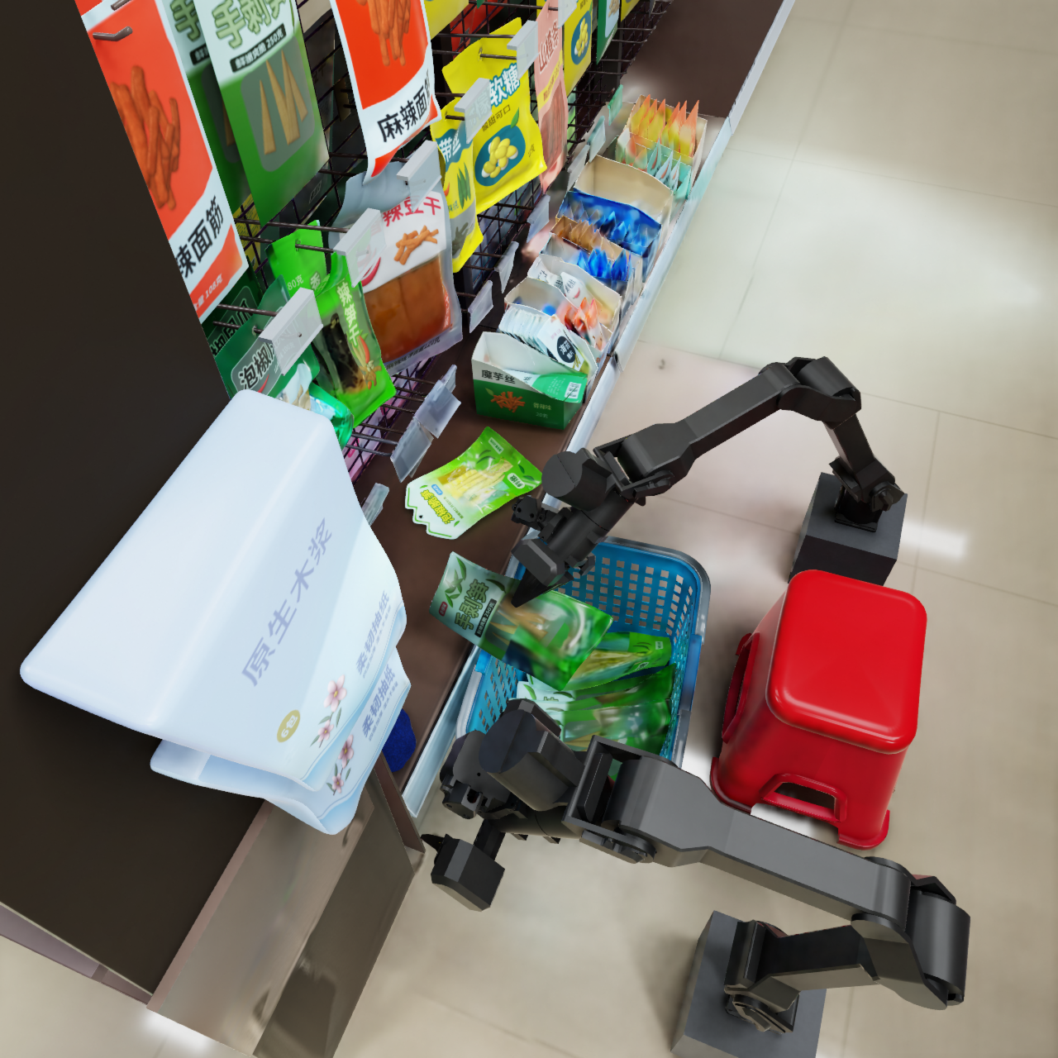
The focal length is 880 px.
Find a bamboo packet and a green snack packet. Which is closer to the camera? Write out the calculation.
Bamboo packet: pixel (464, 603), depth ≈ 116.3 cm
Green snack packet: pixel (482, 472), depth ≈ 146.9 cm
Compare the depths: 116.3 < 146.9
Closer to the camera: bamboo packet
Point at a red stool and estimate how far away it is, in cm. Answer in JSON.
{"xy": [796, 724], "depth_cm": 111.2}
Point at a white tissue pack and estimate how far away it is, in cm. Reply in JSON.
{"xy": [271, 568], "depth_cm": 47.3}
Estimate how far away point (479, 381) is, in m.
1.50
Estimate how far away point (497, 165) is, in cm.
128.1
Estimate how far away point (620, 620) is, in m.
1.42
